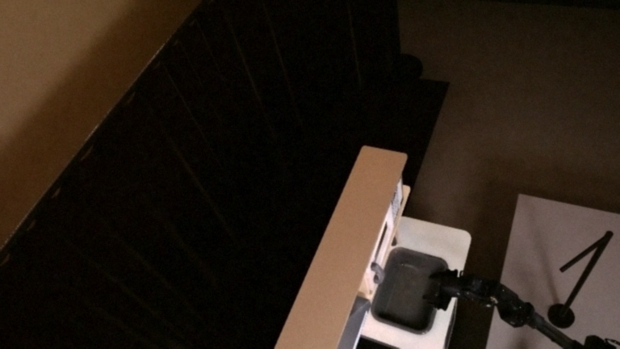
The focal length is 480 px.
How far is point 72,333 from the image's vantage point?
1.473m

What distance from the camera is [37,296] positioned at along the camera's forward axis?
51.49 inches

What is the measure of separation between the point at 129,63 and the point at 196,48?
556 millimetres

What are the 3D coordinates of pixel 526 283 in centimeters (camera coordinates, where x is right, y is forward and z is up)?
(66.4, 148.4, -33.5)

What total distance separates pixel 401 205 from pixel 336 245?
275mm

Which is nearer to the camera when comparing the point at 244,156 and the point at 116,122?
the point at 116,122

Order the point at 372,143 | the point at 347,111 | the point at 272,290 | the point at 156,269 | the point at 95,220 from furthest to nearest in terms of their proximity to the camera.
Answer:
the point at 347,111, the point at 372,143, the point at 272,290, the point at 156,269, the point at 95,220

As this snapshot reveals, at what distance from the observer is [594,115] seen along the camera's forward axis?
232.5 centimetres

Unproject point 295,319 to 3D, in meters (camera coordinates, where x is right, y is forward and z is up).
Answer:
(-0.032, 1.022, -0.306)

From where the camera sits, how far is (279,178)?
247.0 cm

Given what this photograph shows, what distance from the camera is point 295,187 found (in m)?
2.416

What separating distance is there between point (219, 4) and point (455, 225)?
1.333 m

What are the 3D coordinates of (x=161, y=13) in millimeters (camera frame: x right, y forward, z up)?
(-680, 2210, 735)

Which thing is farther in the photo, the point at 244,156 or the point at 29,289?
the point at 244,156

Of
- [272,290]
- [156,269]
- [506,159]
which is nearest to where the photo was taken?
[156,269]

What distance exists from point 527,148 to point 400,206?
1.294 m

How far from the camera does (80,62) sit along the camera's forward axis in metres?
1.874

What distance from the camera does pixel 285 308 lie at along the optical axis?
2.051 metres

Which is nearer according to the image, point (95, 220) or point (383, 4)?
point (95, 220)

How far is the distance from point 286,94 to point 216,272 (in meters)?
0.884

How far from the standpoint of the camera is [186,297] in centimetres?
202.8

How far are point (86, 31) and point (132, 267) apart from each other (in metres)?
0.941

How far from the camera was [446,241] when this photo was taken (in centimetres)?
149.1
